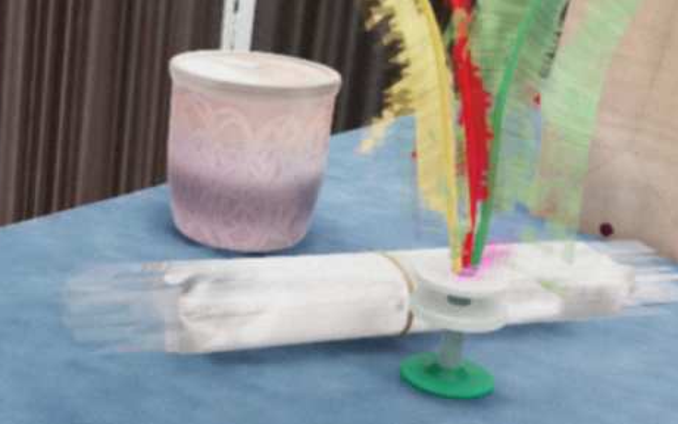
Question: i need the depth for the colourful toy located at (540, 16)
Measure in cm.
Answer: Roughly 49.6 cm

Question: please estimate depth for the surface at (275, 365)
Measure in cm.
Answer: Roughly 51.2 cm

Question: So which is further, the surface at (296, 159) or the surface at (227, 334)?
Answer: The surface at (296, 159)

